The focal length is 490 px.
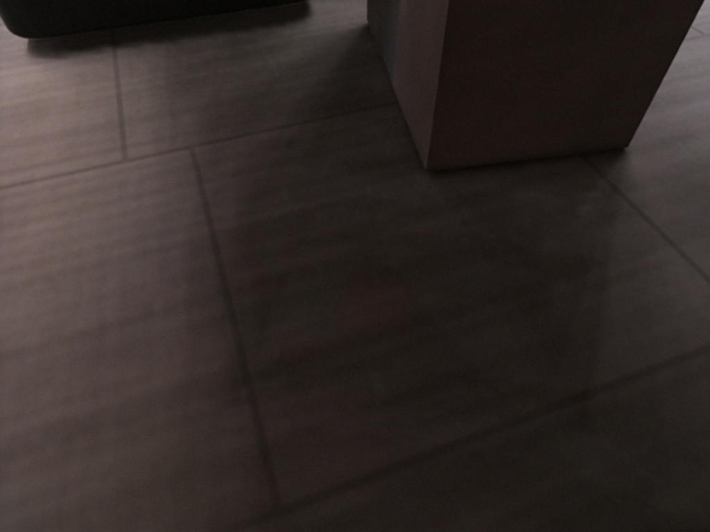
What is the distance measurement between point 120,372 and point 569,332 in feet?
1.46

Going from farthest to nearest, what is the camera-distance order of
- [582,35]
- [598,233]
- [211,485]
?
[598,233] → [582,35] → [211,485]

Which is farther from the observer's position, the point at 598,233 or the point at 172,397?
the point at 598,233

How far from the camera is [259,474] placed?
16.29 inches

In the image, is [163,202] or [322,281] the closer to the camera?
[322,281]

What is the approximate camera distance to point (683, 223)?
1.936 feet

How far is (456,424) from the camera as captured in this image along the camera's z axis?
0.44 meters

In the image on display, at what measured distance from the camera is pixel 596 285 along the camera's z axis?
0.53 meters

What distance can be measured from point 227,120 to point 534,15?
1.437ft

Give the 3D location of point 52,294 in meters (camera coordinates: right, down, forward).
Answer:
(-0.328, 0.031, 0.533)

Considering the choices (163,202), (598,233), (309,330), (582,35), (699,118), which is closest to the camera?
(309,330)

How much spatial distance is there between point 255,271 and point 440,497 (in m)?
0.30

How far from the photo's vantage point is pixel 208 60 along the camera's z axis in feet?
2.75

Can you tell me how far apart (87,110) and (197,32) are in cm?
27.3

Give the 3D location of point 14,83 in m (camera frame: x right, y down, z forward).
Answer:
(-0.555, -0.297, 0.799)

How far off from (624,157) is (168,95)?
2.228 feet

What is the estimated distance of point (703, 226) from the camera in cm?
58.7

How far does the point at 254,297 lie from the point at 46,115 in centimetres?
49.3

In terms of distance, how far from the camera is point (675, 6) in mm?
526

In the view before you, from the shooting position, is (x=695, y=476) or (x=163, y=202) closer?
(x=695, y=476)

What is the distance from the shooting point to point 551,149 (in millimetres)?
656

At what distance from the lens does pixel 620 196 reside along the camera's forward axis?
0.62 metres

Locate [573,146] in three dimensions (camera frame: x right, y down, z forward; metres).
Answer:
(0.292, -0.160, 0.658)
